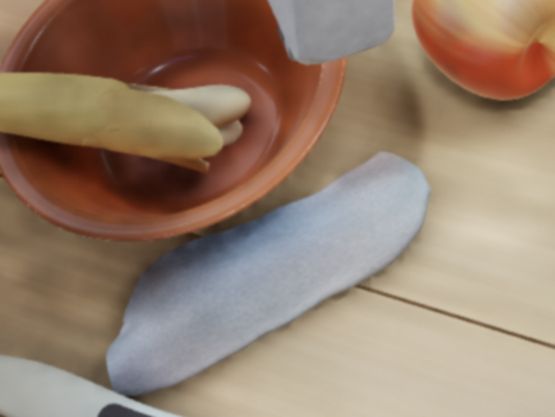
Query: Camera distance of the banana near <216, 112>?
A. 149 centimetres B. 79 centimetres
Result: B
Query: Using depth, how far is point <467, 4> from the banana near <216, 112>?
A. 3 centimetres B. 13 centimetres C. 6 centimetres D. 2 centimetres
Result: B
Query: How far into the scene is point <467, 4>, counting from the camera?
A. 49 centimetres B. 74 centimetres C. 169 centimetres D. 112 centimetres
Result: B
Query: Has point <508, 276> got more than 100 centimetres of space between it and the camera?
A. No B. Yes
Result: A
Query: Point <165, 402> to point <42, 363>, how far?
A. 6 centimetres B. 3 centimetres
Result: A
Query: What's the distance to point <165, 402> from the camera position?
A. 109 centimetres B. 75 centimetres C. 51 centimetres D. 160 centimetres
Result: B
